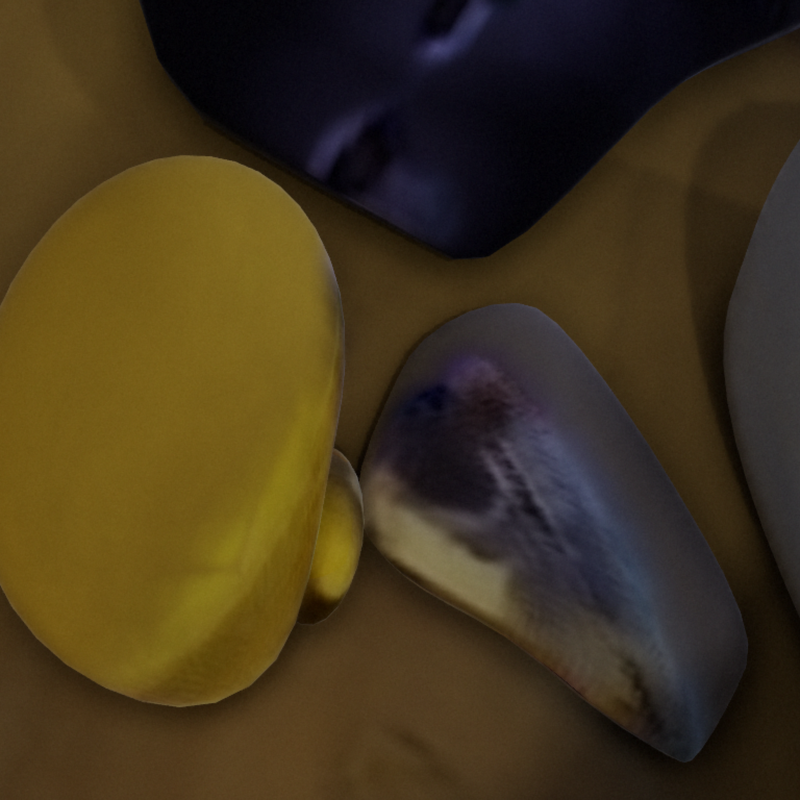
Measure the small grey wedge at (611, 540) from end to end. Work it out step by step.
Physical size ≈ 10.7 cm
Edge pixels: (392, 388), (746, 634)
Size in pixels = sqrt((746 - 392)^2 + (634 - 388)^2) = 431 px
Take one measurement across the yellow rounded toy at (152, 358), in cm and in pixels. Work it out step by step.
Physical size ≈ 12.7 cm
Edge pixels: (133, 166), (188, 706)
Size in pixels = sqrt((188 - 133)^2 + (706 - 166)^2) = 543 px
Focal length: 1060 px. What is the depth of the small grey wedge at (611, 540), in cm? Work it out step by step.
Depth = focal length * physical size / size in pixels = 1060 * 10.7 / 431 = 26.3 cm
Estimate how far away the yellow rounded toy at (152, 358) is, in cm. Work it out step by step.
Depth = focal length * physical size / size in pixels = 1060 * 12.7 / 543 = 24.8 cm
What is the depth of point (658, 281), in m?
0.331
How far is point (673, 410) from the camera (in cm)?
31.1
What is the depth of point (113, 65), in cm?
34.0
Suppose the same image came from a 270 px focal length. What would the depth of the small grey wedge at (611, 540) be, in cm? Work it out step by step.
Depth = focal length * physical size / size in pixels = 270 * 10.7 / 431 = 6.7 cm
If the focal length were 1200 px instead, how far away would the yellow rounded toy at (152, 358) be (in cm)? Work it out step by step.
Depth = focal length * physical size / size in pixels = 1200 * 12.7 / 543 = 28.1 cm
